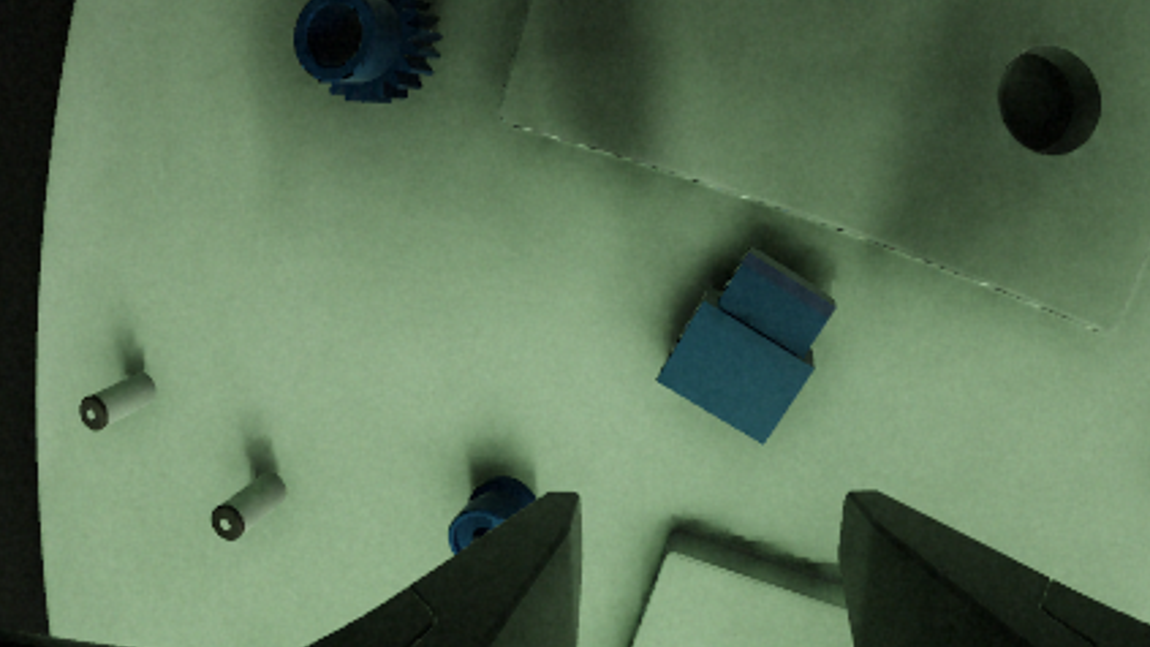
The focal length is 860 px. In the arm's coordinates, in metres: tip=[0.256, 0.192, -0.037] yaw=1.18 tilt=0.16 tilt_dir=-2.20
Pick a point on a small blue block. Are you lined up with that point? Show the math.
Small blue block: at (770, 316)
Where the gripper would land: (735, 410)
Offset right in the image ~ 0.005 m
Offset up in the image ~ 0.019 m
Image right, in the arm's axes = (cos(yaw), sin(yaw)) = (cos(1.18), sin(1.18)) = (0.381, 0.925)
Image up, in the arm's axes = (-sin(yaw), cos(yaw)) = (-0.925, 0.381)
Move = offset right * image right + offset up * image up = 0.005 * (0.381, 0.925) + 0.019 * (-0.925, 0.381) = (-0.016, 0.012) m
New position = tip + move = (0.256, 0.192) + (-0.016, 0.012) = (0.240, 0.204) m
Length of the move = sqrt((-0.016)**2 + 0.012**2) = 0.02000 m
Lined up (within 0.02 m)? 0.02000 >= 0.02, so no
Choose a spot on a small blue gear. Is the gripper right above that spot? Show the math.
Small blue gear: at (368, 63)
Where the gripper would land: (735, 410)
Offset right in the image ~ -0.058 m
Offset up in the image ~ 0.062 m
Image right, in the arm's axes = (cos(yaw), sin(yaw)) = (cos(1.18), sin(1.18)) = (0.381, 0.925)
Image up, in the arm's axes = (-sin(yaw), cos(yaw)) = (-0.925, 0.381)
Move = offset right * image right + offset up * image up = -0.058 * (0.381, 0.925) + 0.062 * (-0.925, 0.381) = (-0.079, -0.030) m
New position = tip + move = (0.256, 0.192) + (-0.079, -0.030) = (0.177, 0.162) m
Length of the move = sqrt((-0.079)**2 + (-0.030)**2) = 0.085 m
Lined up (within 0.02 m)? 0.085 >= 0.02, so no
